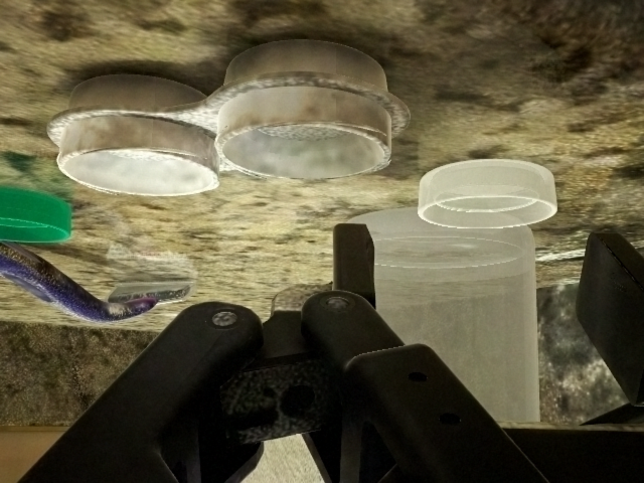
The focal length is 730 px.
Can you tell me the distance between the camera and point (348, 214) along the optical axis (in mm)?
207

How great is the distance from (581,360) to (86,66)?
0.253m

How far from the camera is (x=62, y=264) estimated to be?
11.86 inches

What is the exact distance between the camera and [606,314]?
15.0 centimetres

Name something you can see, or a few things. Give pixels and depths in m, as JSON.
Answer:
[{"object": "dark blue razor", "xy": [56, 288], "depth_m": 0.263}]

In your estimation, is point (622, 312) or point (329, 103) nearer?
point (329, 103)

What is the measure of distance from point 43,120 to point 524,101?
9.0 centimetres

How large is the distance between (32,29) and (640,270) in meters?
0.116

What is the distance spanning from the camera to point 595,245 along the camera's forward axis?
0.524 feet

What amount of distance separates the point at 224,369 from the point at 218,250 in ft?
0.521

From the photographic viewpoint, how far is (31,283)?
0.836 ft

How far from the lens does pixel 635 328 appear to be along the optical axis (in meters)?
0.137

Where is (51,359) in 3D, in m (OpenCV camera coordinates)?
(-0.215, 0.094, 0.578)

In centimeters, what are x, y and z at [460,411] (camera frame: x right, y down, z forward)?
(1.7, 2.0, 8.7)

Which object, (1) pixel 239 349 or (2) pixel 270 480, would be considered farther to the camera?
(2) pixel 270 480

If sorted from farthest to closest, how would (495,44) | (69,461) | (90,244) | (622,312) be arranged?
(90,244)
(622,312)
(495,44)
(69,461)

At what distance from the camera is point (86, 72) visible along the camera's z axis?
119mm

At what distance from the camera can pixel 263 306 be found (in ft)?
1.402
